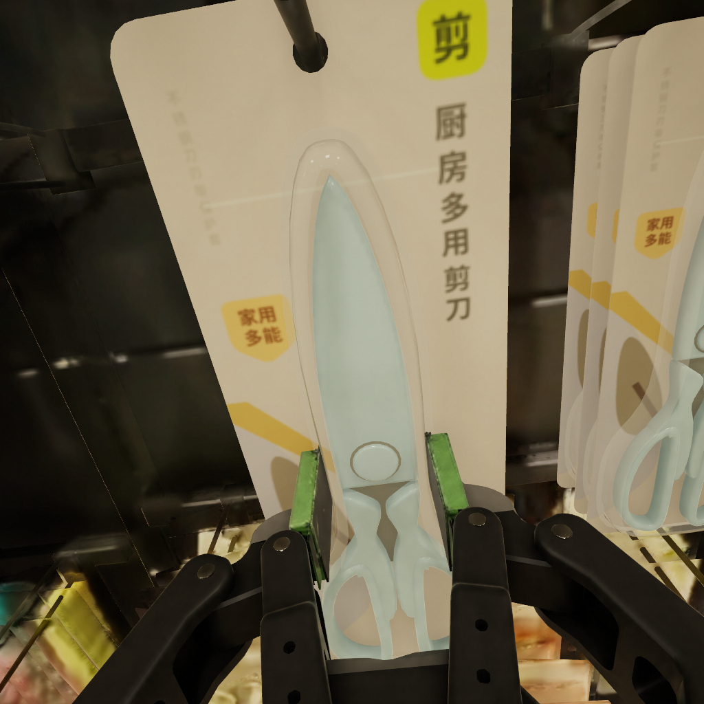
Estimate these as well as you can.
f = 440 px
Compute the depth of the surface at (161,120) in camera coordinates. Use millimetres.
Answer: about 110 mm
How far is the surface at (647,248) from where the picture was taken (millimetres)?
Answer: about 202 mm
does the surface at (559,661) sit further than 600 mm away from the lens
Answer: no
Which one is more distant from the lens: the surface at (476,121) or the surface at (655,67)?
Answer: the surface at (655,67)
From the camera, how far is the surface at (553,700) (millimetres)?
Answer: about 309 mm
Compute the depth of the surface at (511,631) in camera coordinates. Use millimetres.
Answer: about 82 mm
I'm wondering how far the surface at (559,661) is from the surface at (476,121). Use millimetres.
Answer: about 345 mm
